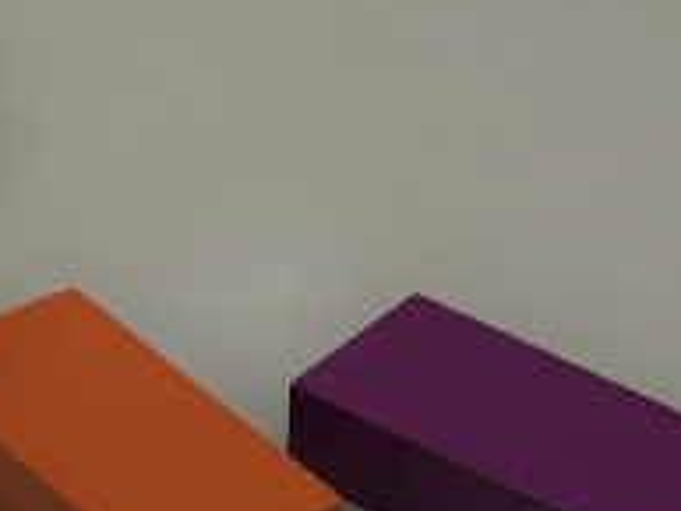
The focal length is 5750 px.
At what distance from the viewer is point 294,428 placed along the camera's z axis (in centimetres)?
73.4

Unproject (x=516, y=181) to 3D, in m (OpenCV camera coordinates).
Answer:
(0.025, -0.010, 0.799)

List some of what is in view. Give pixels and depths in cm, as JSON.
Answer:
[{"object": "orange block", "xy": [118, 463], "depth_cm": 71.4}]

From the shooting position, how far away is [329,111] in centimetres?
81.3

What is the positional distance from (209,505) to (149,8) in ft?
0.470

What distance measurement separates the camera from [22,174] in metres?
0.796

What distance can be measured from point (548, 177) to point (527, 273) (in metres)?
0.024

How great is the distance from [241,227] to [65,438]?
7.7cm

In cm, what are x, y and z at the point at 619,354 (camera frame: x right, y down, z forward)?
(3.7, 1.3, 76.5)

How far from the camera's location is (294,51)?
0.826 metres

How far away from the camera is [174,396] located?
2.385 ft

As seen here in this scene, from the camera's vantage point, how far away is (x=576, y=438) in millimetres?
723

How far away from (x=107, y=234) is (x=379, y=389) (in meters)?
0.068

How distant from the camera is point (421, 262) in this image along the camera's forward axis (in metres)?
0.782

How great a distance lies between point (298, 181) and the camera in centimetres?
79.7
